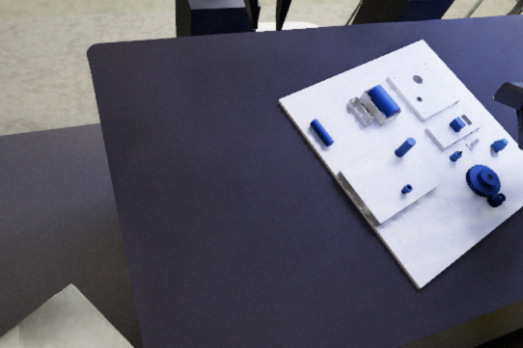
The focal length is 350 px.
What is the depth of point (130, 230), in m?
0.48
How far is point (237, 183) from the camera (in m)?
0.54
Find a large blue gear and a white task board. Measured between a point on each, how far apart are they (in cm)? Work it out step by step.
Large blue gear: at (474, 176), depth ≈ 61.4 cm
White task board: at (371, 139), depth ≈ 61.2 cm
Gap in the image plane ≈ 19.2 cm
Depth gap = 61.4 - 61.2 = 0.2 cm
Total distance = √(gap in the image plane² + depth gap²) = √(19.2² + 0.2²) = 19.2 cm
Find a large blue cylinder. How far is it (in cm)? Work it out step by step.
Position in the image: (382, 102)
Opposite edges: (372, 88), (393, 113)
Apparent span = √((393 - 372)² + (113 - 88)²) = 33 px
Real span ≈ 5.9 cm
Distance = focal length × real span / apparent span = 350 × 5.9 / 33 = 62.6 cm
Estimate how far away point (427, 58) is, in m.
0.72
